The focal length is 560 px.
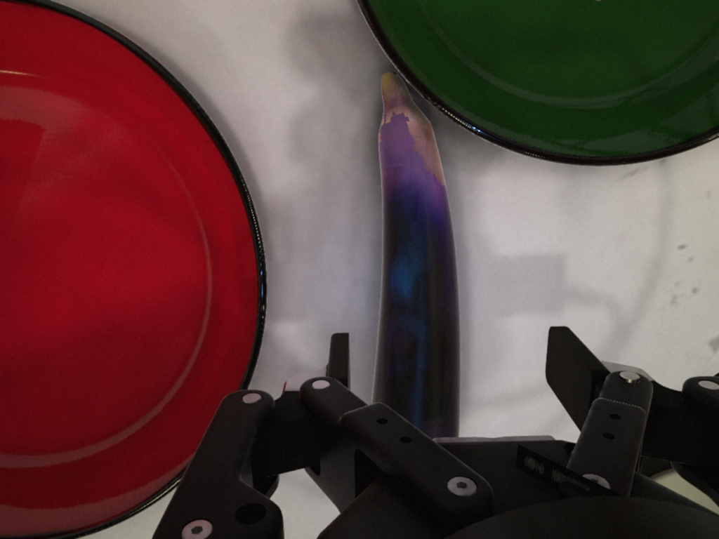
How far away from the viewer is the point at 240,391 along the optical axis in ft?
0.501

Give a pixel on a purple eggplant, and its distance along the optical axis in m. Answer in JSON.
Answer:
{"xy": [410, 271], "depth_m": 0.243}

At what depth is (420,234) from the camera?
242 mm

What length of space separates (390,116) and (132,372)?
0.574 ft

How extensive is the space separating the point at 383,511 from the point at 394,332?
13.8cm

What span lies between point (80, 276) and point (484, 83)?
0.211 meters

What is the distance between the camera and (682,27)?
258mm

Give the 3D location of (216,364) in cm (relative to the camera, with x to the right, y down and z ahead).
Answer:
(-6.7, 4.5, 26.4)

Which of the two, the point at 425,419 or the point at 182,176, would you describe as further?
the point at 182,176

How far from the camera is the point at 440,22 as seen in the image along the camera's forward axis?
10.11 inches

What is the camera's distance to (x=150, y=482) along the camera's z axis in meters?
0.262

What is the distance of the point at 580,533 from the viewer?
69 millimetres

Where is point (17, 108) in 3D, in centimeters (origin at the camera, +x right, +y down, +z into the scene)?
(-15.8, -7.5, 26.1)

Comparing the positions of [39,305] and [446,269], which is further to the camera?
[39,305]

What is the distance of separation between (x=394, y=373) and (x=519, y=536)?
0.176m

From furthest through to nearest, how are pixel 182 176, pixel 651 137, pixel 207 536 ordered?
pixel 182 176 > pixel 651 137 > pixel 207 536

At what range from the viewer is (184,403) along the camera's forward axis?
272 mm

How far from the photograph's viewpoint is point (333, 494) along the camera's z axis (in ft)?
0.477
